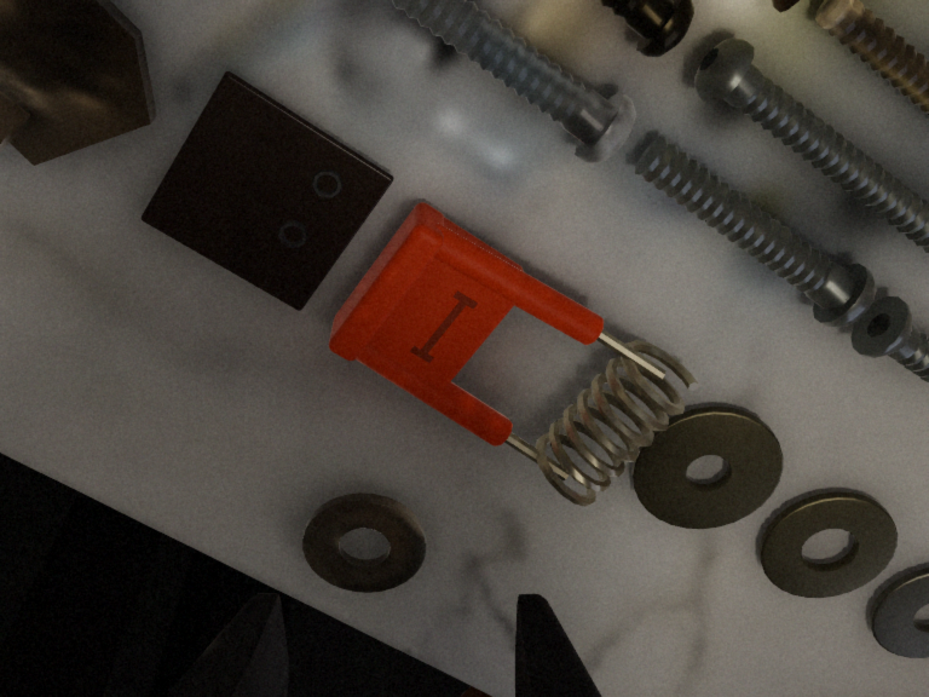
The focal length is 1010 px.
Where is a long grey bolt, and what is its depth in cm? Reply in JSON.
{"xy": [820, 143], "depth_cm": 11.3}
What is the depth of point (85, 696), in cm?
52.5
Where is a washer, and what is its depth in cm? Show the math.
Position in the image: (356, 575)
Edge pixels: (302, 537), (425, 548)
Span in the image = √((425 − 302)² + (548 − 537)²) = 123 px
Actual span ≈ 1.8 cm
Depth = focal length × actual span ÷ span in the image = 1010 × 1.8 ÷ 123 = 14.8 cm
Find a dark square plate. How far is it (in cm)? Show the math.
Position in the image: (275, 220)
Edge pixels: (183, 144), (344, 248)
Span in the image = √((344 − 183)² + (248 − 144)²) = 192 px
Actual span ≈ 2.2 cm
Depth = focal length × actual span ÷ span in the image = 1010 × 2.2 ÷ 192 = 11.6 cm
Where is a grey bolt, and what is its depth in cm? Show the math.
Position in the image: (719, 208)
Edge pixels: (637, 162), (867, 310)
Span in the image = √((867 − 637)² + (310 − 162)²) = 274 px
Actual span ≈ 3.3 cm
Depth = focal length × actual span ÷ span in the image = 1010 × 3.3 ÷ 274 = 12.2 cm
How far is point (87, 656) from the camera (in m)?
0.543
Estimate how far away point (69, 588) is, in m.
0.567
